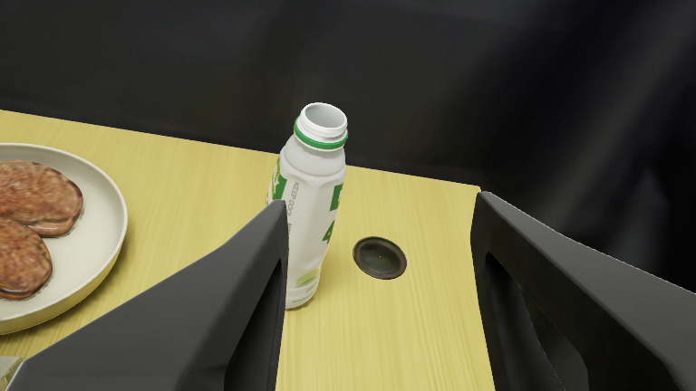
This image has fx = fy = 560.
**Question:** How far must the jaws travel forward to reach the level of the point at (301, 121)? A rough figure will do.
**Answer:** 26 cm.

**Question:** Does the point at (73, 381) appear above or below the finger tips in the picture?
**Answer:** Below.

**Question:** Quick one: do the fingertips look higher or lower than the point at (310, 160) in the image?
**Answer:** Lower.

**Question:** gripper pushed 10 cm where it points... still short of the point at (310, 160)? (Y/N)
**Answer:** Y.

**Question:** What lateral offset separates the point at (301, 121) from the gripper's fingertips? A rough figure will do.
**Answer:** Left by 4 cm.

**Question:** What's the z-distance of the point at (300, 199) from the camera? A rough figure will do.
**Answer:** 43 cm.

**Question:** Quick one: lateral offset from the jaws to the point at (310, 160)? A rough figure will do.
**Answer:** Left by 4 cm.

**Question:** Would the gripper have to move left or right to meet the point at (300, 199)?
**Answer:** Left.

